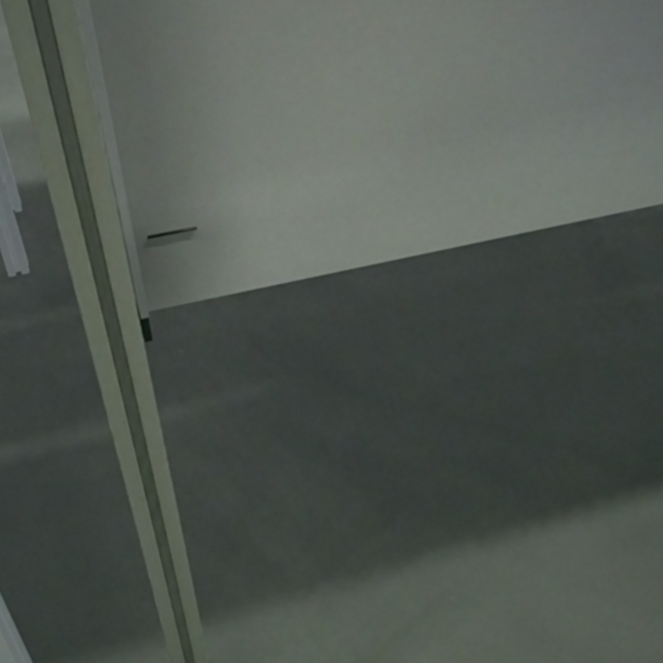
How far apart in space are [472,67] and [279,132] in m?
0.115

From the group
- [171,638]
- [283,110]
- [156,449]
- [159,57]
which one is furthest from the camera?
[171,638]

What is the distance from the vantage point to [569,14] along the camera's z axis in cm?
47.6

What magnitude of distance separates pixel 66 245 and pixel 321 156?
5.86 inches

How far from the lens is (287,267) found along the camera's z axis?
1.723 ft

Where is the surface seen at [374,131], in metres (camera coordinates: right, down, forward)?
(0.024, -0.113, 0.483)

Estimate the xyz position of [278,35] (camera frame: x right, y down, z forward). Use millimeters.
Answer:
(-27, -149, 429)

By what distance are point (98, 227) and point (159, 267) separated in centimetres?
6.6

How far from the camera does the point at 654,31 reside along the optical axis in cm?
50.2

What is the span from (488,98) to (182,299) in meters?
0.215

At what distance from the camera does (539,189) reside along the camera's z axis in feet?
1.808

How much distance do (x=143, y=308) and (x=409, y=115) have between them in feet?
0.623

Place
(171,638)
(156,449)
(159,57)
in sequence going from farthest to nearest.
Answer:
(171,638) → (156,449) → (159,57)

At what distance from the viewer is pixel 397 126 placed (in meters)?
0.486

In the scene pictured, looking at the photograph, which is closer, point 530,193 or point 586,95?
point 586,95

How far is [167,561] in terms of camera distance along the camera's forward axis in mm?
639

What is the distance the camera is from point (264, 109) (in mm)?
453

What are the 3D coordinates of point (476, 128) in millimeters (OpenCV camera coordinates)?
(85, -120, 505)

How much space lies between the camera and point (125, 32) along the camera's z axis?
40.4cm

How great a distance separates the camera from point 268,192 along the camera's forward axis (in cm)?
48.6

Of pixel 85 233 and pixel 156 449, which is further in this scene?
pixel 156 449

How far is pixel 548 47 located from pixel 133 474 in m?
0.364
